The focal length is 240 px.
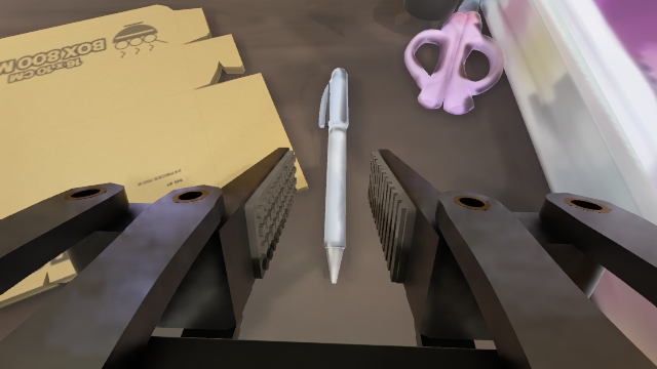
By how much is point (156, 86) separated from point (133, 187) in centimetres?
8.3

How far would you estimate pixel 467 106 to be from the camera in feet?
0.540

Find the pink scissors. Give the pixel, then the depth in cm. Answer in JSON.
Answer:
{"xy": [456, 49], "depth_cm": 18.7}

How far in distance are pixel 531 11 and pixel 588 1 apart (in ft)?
0.090

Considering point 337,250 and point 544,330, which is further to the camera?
point 337,250

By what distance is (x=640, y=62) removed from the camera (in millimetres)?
126

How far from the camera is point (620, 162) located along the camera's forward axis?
0.366ft

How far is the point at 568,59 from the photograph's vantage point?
0.138 meters

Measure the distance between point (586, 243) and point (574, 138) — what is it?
0.463 feet

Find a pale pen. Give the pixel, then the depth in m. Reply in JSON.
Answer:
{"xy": [337, 212], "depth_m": 0.133}

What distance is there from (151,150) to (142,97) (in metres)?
0.049

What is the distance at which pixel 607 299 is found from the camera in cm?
11.7

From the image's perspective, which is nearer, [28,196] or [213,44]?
[28,196]

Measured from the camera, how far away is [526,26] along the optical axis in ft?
0.544

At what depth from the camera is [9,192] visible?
14.5 centimetres

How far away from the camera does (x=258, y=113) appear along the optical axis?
6.70 inches

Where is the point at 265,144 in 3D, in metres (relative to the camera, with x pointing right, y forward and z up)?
(-0.043, 0.160, 0.027)

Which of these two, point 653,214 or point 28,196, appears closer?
point 653,214

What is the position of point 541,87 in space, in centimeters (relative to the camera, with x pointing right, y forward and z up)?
(13.8, 15.3, 6.3)
